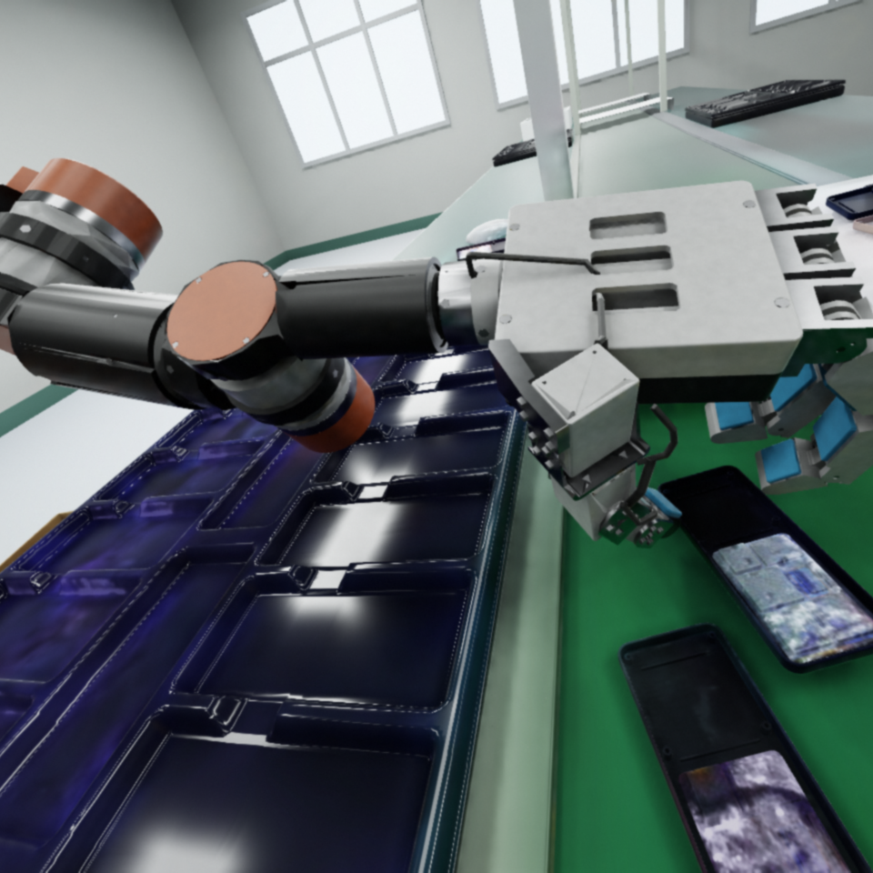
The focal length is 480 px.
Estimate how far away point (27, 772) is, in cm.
23.6
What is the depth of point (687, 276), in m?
0.20
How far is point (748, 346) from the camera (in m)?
0.17
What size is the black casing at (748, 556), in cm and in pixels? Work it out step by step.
True span ≈ 13.0 cm
Endpoints: (670, 481), (856, 659)
Span in pixels = √((856 - 670)² + (659 - 481)²) = 257 px
